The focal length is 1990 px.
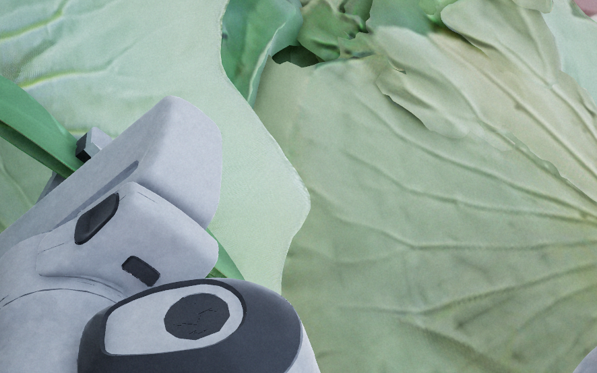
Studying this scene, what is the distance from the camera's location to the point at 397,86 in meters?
1.715

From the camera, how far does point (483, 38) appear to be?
1.770 metres

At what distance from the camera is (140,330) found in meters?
0.969

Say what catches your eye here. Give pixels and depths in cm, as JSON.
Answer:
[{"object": "green leaf", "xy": [442, 98], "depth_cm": 171.4}]

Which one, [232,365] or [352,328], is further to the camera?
[352,328]

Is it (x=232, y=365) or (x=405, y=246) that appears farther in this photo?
(x=405, y=246)

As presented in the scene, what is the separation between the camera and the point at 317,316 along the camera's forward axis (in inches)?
62.39

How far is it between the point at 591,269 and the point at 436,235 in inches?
5.20

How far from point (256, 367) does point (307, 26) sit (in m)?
0.822

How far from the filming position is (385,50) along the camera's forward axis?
1.729 metres

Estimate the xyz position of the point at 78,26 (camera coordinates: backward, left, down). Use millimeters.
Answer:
(-1231, 136, -99)

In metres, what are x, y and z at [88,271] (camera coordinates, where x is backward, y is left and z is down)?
(-1.033, 0.109, 0.044)

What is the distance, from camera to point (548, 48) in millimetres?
1776

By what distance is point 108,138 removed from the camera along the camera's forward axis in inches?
46.19

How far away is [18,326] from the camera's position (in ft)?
3.336

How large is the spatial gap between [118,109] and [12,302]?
0.732 feet

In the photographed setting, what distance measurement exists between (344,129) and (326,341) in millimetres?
195

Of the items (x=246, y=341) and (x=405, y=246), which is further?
(x=405, y=246)
